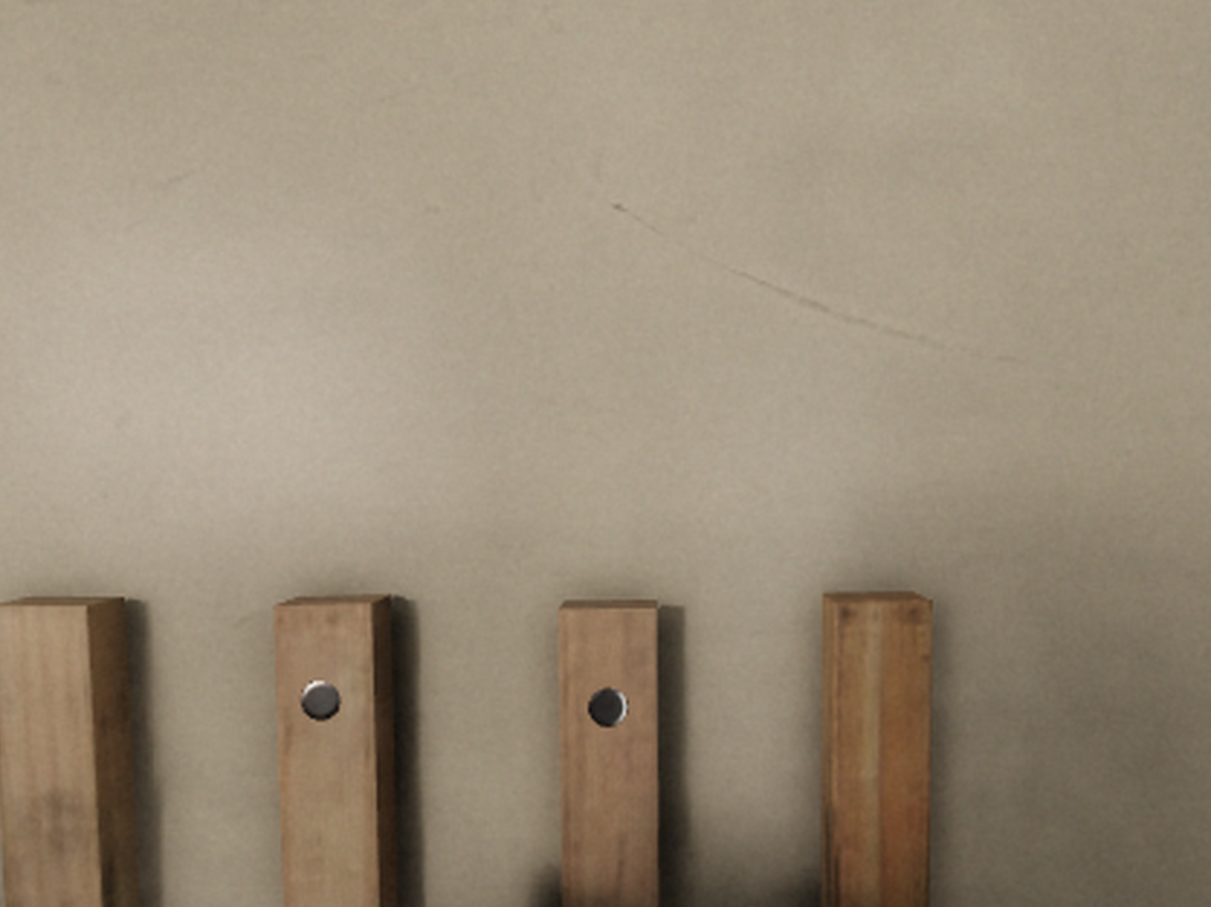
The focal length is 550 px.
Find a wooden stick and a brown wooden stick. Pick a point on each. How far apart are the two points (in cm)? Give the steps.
Wooden stick: pixel (612, 841), depth ≈ 10.0 cm
Brown wooden stick: pixel (861, 838), depth ≈ 10.1 cm
Gap across the image ≈ 4.5 cm
Depth gap = 10.1 - 10.0 = 0.1 cm
Straight-line distance = √(gap across the image² + depth gap²) = √(4.5² + 0.1²) = 4.5 cm
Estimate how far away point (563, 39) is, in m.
0.101
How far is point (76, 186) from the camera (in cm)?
10.1
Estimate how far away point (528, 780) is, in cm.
10.7
